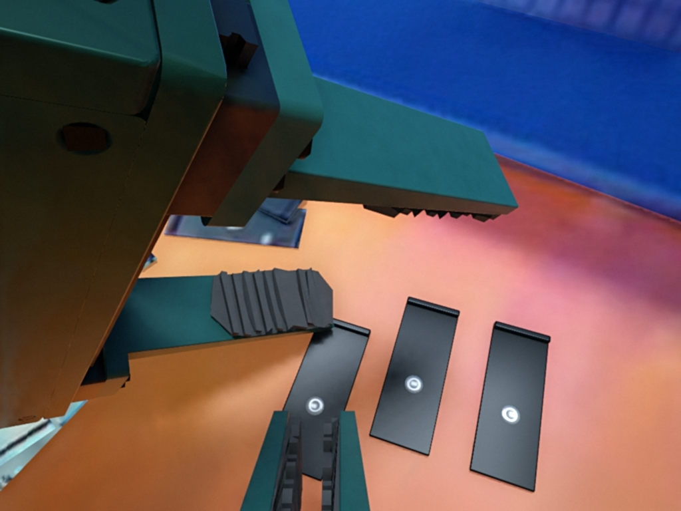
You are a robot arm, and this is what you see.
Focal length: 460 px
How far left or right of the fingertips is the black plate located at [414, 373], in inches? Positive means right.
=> 1.4
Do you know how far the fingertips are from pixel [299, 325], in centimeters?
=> 5.3
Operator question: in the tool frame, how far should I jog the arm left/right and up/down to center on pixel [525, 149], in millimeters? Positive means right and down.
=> 97, -76
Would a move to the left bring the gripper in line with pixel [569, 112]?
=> No
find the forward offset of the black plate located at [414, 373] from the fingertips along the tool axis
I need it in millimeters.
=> 52
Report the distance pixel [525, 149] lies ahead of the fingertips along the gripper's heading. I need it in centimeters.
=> 12.4
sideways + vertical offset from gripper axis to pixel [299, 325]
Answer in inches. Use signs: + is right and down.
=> -0.3, -0.6
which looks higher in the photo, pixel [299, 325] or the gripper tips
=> Pixel [299, 325]
